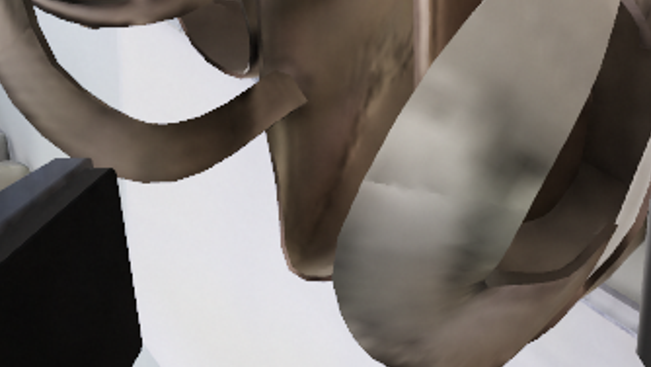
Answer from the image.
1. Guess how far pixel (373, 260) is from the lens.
7.8 cm
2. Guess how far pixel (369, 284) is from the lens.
8.2 cm
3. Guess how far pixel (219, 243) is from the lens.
88.0 cm
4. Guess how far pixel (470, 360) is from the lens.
13.6 cm
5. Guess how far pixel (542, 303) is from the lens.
14.9 cm
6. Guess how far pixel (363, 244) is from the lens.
7.7 cm
